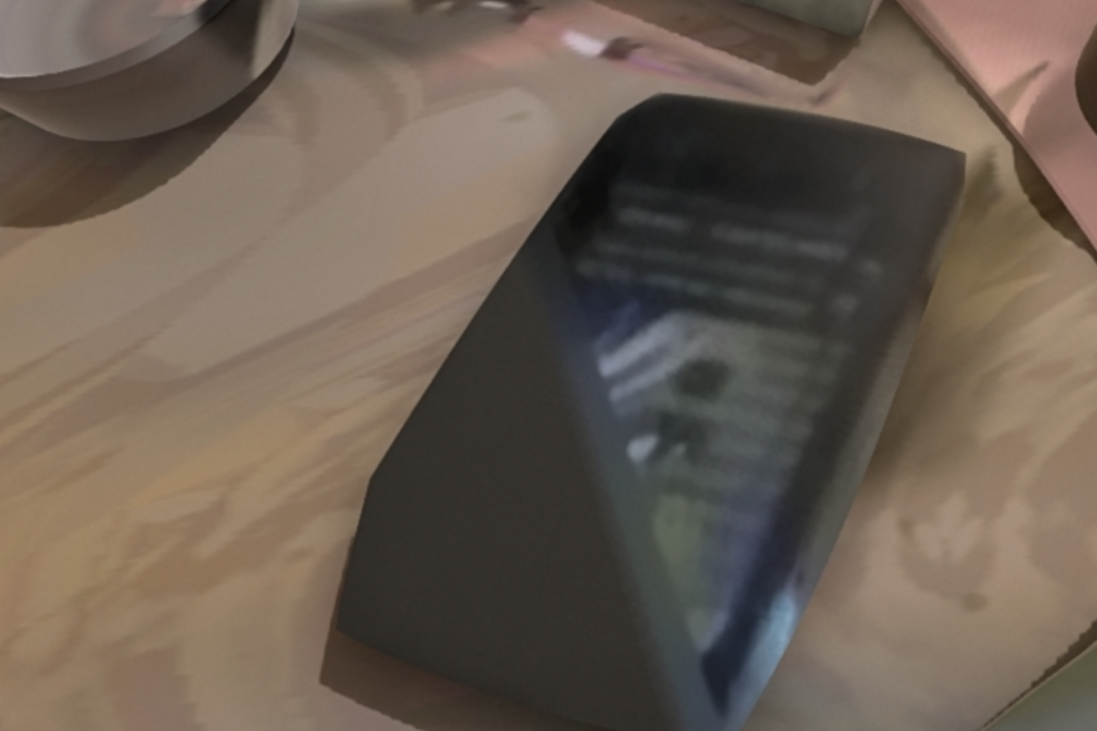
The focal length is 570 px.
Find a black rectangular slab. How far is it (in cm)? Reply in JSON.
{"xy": [634, 580], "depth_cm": 10.3}
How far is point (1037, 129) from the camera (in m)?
0.141
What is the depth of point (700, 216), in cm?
12.5
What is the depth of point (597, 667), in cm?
9.9
